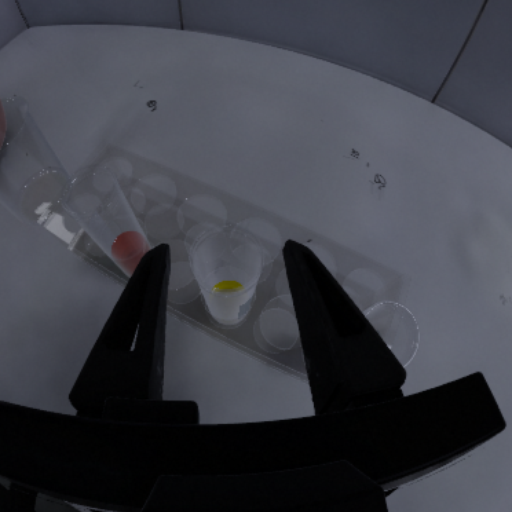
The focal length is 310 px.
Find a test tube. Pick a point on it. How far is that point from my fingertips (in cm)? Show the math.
Where the fingertips would meet: at (227, 254), depth ≈ 12.0 cm
Test tube: at (241, 252), depth ≈ 14.9 cm
Forward = object depth - fingertip depth = 14.9 - 12.0 = 2.9 cm
Right of the fingertips ≈ 0.8 cm
Down from the fingertips ≈ 0.2 cm
Straight-line distance = √(forward² + right² + down²) = √(2.9² + 0.8² + 0.2²) = 3.0 cm
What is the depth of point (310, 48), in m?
0.373
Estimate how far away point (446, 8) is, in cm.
22.3
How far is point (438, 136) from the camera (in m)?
0.311
